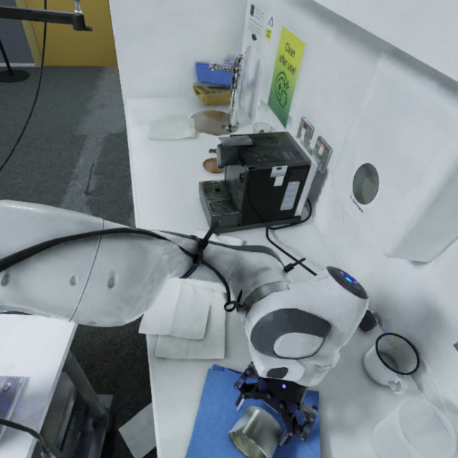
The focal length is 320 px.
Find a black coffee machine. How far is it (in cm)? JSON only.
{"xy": [270, 183], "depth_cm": 90.3}
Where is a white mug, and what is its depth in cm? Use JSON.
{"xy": [399, 360], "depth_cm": 74.2}
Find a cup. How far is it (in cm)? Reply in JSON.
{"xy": [245, 434], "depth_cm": 55.3}
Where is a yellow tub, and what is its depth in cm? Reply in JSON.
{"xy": [205, 94], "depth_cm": 163.9}
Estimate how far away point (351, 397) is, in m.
0.697
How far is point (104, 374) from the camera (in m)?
1.520
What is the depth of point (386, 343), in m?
0.744
